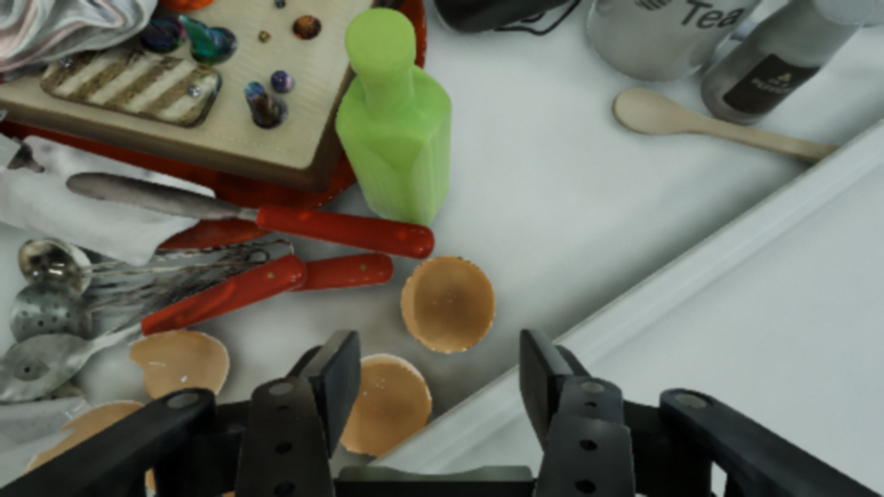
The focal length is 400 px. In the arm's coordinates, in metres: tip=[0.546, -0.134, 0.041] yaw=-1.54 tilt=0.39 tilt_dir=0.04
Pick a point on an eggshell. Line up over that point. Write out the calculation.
Eggshell: at (460, 313)
Going straight down, the gripper lands at: (439, 351)
Error right in the image ≈ 0.011 m
Error up in the image ≈ 0.021 m
Image right, in the arm's axes = (cos(yaw), sin(yaw)) = (cos(-1.54), sin(-1.54)) = (0.031, -1.000)
Image up, in the arm's axes = (-sin(yaw), cos(yaw)) = (1.000, 0.031)
Move = error right × image right + error up × image up = 0.011 × (0.031, -1.000) + 0.021 × (1.000, 0.031) = (0.021, -0.010) m
Target = tip + move = (0.546, -0.134) + (0.021, -0.010) = (0.567, -0.144) m
Distance to move = √(0.021² + (-0.010)²) = 0.023 m
Lined up before the move (within 0.02 m)? 0.023 ≥ 0.02, so no
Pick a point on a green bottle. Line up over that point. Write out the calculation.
Green bottle: at (387, 135)
Going straight down, the gripper lands at: (439, 351)
Error right in the image ≈ -0.019 m
Error up in the image ≈ 0.076 m
Image right, in the arm's axes = (cos(yaw), sin(yaw)) = (cos(-1.54), sin(-1.54)) = (0.031, -1.000)
Image up, in the arm's axes = (-sin(yaw), cos(yaw)) = (1.000, 0.031)
Move = error right × image right + error up × image up = -0.019 × (0.031, -1.000) + 0.076 × (1.000, 0.031) = (0.075, 0.021) m
Target = tip + move = (0.546, -0.134) + (0.075, 0.021) = (0.621, -0.113) m
Distance to move = √(0.075² + 0.021²) = 0.078 m
Lined up before the move (within 0.02 m)? 0.078 ≥ 0.02, so no
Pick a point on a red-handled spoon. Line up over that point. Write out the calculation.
Red-handled spoon: at (277, 280)
Going straight down, the gripper lands at: (439, 351)
Error right in the image ≈ -0.082 m
Error up in the image ≈ 0.035 m
Image right, in the arm's axes = (cos(yaw), sin(yaw)) = (cos(-1.54), sin(-1.54)) = (0.031, -1.000)
Image up, in the arm's axes = (-sin(yaw), cos(yaw)) = (1.000, 0.031)
Move = error right × image right + error up × image up = -0.082 × (0.031, -1.000) + 0.035 × (1.000, 0.031) = (0.032, 0.083) m
Target = tip + move = (0.546, -0.134) + (0.032, 0.083) = (0.578, -0.051) m
Distance to move = √(0.032² + 0.083²) = 0.089 m
Lined up before the move (within 0.02 m)? 0.089 ≥ 0.02, so no
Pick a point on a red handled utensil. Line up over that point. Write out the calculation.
Red handled utensil: at (309, 223)
Going straight down, the gripper lands at: (439, 351)
Error right in the image ≈ -0.064 m
Error up in the image ≈ 0.061 m
Image right, in the arm's axes = (cos(yaw), sin(yaw)) = (cos(-1.54), sin(-1.54)) = (0.031, -1.000)
Image up, in the arm's axes = (-sin(yaw), cos(yaw)) = (1.000, 0.031)
Move = error right × image right + error up × image up = -0.064 × (0.031, -1.000) + 0.061 × (1.000, 0.031) = (0.059, 0.066) m
Target = tip + move = (0.546, -0.134) + (0.059, 0.066) = (0.605, -0.068) m
Distance to move = √(0.059² + 0.066²) = 0.089 m
Lined up before the move (within 0.02 m)? 0.089 ≥ 0.02, so no
